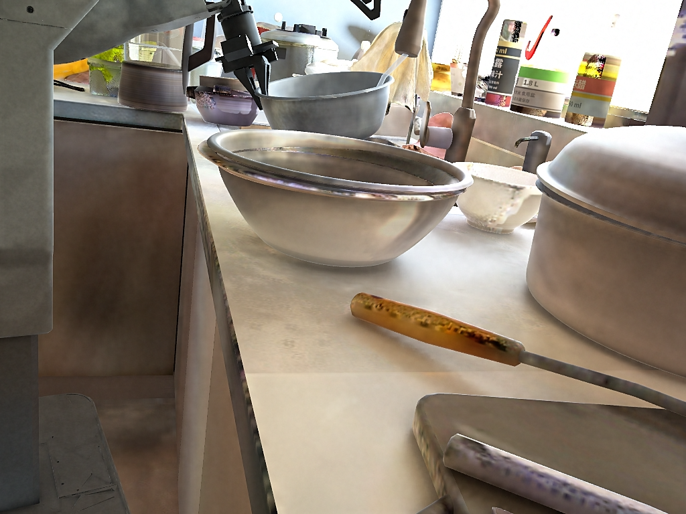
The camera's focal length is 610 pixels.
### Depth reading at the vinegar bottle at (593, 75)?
111.4 centimeters

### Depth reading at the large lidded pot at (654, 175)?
45.1 centimeters

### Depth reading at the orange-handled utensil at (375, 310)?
45.0 centimeters

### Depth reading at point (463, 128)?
118.9 centimeters

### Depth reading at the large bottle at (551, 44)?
118.1 centimeters

